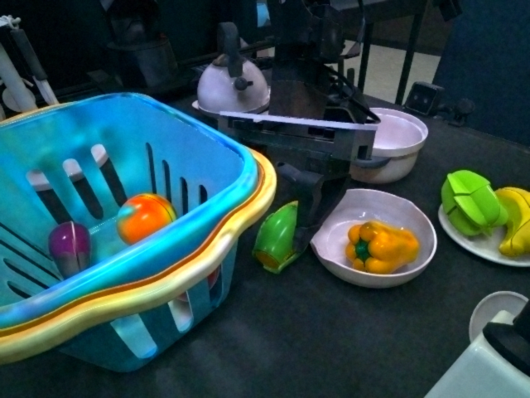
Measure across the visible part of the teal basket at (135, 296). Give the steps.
True size ≈ 24.6 cm
Edge pixels: (138, 93), (138, 368)
Size in pixels = 368 − 93 = 275 px
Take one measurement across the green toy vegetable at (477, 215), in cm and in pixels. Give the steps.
True size ≈ 4.6 cm
Edge pixels: (464, 195), (491, 236)
Size in pixels = √((491 − 464)² + (236 − 195)²) = 49 px
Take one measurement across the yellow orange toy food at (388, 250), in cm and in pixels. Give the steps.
True size ≈ 5.1 cm
Edge pixels: (361, 245), (417, 256)
Size in pixels = √((417 − 361)² + (256 − 245)²) = 57 px
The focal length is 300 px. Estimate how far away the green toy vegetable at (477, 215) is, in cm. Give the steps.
Distance from the camera = focal length × true size ÷ size in pixels = 300 × 4.6 ÷ 49 = 28.2 cm
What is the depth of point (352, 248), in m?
0.274
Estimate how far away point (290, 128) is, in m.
0.518
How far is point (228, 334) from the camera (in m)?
0.243
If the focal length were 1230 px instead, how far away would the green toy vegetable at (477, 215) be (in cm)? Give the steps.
Distance from the camera = focal length × true size ÷ size in pixels = 1230 × 4.6 ÷ 49 = 115.5 cm
